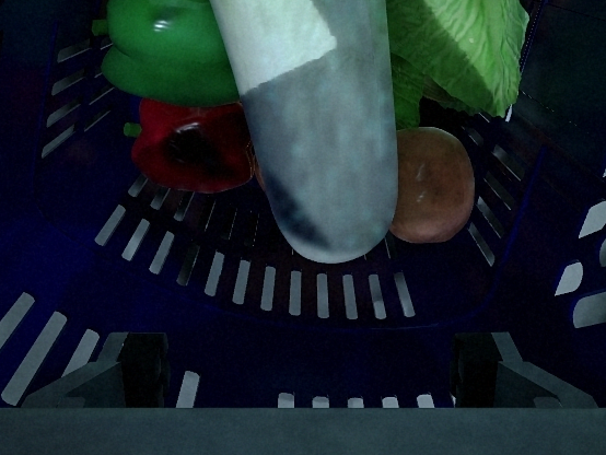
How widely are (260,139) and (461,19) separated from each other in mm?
108

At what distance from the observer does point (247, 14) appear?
313 millimetres

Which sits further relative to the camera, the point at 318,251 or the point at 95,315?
the point at 318,251

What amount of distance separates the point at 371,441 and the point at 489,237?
0.904 feet

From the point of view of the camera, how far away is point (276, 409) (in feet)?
0.511

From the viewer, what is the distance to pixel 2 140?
315mm

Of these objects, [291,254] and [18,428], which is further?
[291,254]

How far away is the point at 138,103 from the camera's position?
1.691 feet

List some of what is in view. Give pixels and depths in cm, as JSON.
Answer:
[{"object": "cabbage", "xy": [324, 56], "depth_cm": 31.7}]

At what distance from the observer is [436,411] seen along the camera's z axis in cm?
15.4

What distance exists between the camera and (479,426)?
149mm

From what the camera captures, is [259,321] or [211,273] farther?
[211,273]

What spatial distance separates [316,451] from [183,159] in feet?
0.974

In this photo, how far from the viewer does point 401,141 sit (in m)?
0.398

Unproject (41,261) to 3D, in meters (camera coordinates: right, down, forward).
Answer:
(-0.117, 0.015, 0.344)

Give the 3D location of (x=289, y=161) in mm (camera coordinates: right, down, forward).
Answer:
(-6, -30, 343)

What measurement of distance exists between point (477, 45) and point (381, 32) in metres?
0.058

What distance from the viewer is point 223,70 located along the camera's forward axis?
15.03 inches
